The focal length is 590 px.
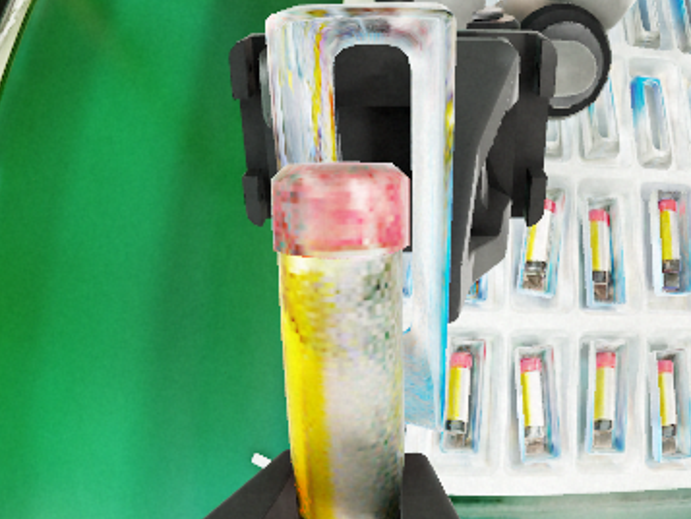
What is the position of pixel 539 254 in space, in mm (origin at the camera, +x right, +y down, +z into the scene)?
(136, -2, 400)

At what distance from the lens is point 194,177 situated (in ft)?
1.758

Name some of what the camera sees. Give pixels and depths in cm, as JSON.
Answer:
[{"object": "plastic case", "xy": [302, 132], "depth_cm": 9.7}, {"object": "battery", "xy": [339, 392], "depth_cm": 6.8}]

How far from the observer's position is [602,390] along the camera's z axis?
1.216 feet

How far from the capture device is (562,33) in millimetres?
262

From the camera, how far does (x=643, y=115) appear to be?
1.336 ft

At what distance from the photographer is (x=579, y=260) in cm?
40.8

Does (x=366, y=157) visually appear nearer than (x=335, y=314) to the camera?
No

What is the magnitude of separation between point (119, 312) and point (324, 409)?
0.490 metres

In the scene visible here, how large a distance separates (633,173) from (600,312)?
108 millimetres

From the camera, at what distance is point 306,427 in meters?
0.071

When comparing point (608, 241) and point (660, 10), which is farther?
point (660, 10)

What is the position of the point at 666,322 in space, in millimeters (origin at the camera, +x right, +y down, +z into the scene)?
(223, 48, 368)

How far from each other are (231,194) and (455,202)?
43.8cm

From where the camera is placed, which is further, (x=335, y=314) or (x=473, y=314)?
(x=473, y=314)

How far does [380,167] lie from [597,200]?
38.0cm

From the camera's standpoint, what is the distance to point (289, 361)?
0.071m

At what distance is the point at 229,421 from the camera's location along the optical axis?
47.7cm
